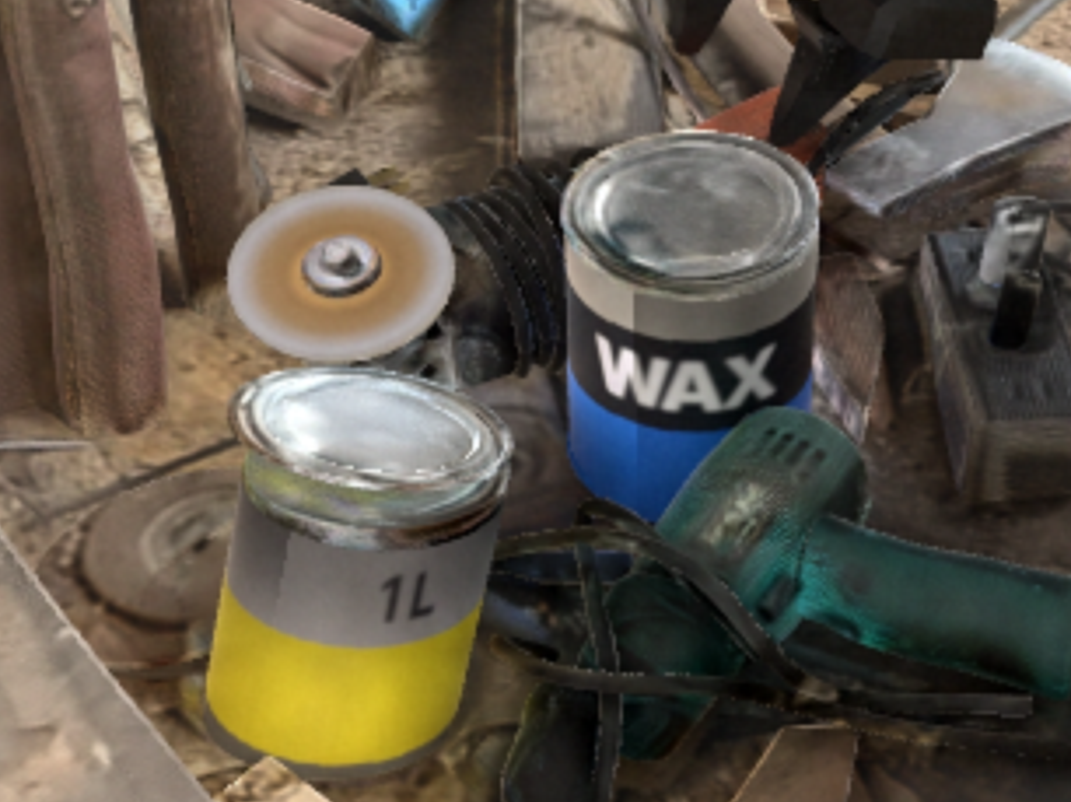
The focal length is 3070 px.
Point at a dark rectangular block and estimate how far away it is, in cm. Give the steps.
Position in the image: (1023, 439)
Edge pixels: (934, 364), (1070, 338)
Size in the image = √((1070 − 934)² + (364 − 338)²) = 138 px
Actual size ≈ 5.5 cm
Distance = focal length × actual size ÷ size in the image = 3070 × 5.5 ÷ 138 = 122.4 cm
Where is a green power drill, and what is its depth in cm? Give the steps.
Position in the image: (978, 621)
Edge pixels: (693, 469), (1070, 688)
Size in the image = √((1070 − 693)² + (688 − 469)²) = 436 px
Actual size ≈ 15.6 cm
Distance = focal length × actual size ÷ size in the image = 3070 × 15.6 ÷ 436 = 109.8 cm
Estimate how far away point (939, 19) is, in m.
1.124
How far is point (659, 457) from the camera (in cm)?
114.7
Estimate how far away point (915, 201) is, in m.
1.258
